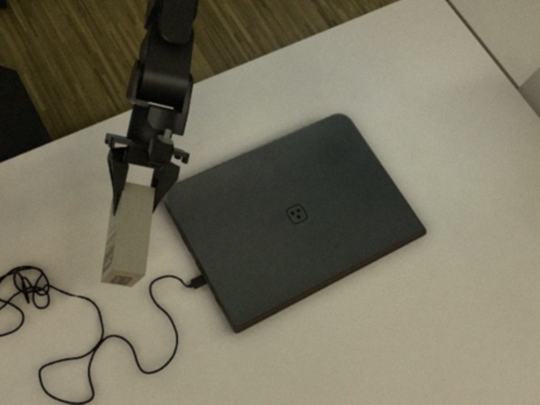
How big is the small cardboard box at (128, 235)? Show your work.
Actual size ≈ 13.1 cm
Edges: (122, 285), (135, 184)
Size in pixels = √((135 - 122)² + (285 - 184)²) = 102 px
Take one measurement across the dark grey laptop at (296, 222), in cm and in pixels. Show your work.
Actual size ≈ 24.5 cm
Edges: (257, 147), (330, 285)
Size in pixels = √((330 - 257)² + (285 - 147)²) = 156 px
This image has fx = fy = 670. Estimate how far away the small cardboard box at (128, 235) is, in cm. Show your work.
Depth = focal length × actual size / size in pixels = 670 × 13.1 / 102 = 86.0 cm
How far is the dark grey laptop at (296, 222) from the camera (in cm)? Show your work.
Depth = focal length × actual size / size in pixels = 670 × 24.5 / 156 = 105.2 cm
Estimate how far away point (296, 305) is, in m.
1.00
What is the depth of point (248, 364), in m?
0.96
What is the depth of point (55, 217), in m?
1.01
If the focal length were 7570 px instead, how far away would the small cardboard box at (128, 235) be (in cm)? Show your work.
Depth = focal length × actual size / size in pixels = 7570 × 13.1 / 102 = 972.2 cm
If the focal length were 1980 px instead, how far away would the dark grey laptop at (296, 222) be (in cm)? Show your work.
Depth = focal length × actual size / size in pixels = 1980 × 24.5 / 156 = 311.0 cm
